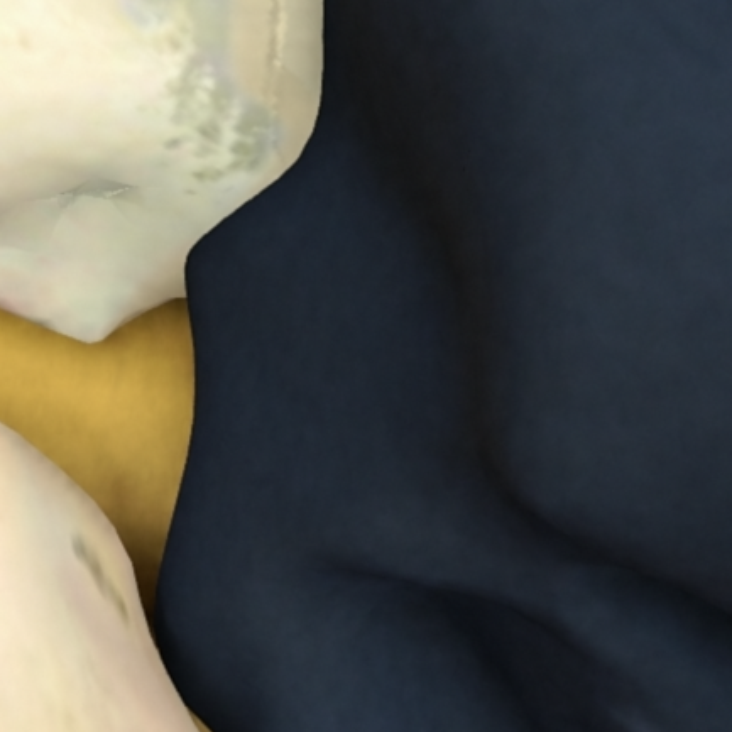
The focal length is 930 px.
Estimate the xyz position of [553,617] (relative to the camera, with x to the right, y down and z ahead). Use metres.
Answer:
(0.019, 0.025, 0.094)

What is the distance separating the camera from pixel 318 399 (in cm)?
10.9

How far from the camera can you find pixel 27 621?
90mm

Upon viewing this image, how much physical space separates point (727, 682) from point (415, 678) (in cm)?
4.7

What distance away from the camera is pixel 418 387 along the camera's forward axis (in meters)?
0.095

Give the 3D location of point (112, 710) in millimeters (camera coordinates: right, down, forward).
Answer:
(-25, 34, 91)

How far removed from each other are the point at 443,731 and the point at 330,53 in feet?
0.292

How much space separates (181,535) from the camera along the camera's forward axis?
0.414 feet

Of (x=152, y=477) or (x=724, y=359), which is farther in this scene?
(x=152, y=477)

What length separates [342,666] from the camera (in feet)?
0.399

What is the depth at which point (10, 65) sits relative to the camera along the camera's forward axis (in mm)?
104

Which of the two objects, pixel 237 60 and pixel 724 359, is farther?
pixel 237 60

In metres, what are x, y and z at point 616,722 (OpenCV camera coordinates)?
(0.026, 0.037, 0.099)

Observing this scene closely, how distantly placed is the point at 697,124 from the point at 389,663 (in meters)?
0.085

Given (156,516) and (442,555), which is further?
(156,516)

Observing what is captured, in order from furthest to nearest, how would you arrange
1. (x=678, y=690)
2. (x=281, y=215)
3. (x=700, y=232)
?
(x=281, y=215), (x=678, y=690), (x=700, y=232)

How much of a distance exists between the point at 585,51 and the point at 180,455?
117mm

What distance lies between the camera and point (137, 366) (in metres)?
0.166

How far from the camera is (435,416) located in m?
0.092

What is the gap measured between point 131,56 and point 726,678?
9.2 cm

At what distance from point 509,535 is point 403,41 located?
0.047 m

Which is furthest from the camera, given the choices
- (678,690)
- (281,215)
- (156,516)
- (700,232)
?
(156,516)

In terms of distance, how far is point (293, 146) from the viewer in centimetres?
11.7
